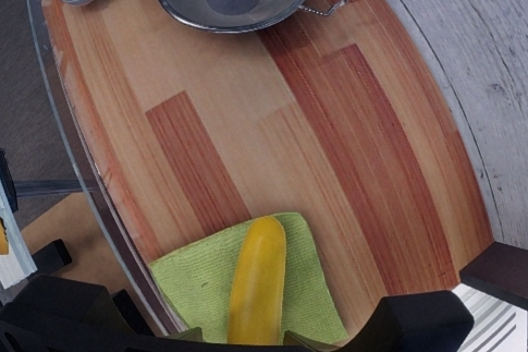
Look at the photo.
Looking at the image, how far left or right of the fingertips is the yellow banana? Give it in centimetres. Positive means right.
+1.0

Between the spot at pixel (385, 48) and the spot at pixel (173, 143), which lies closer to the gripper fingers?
spot at pixel (173, 143)

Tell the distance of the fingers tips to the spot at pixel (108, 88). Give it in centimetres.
17.8

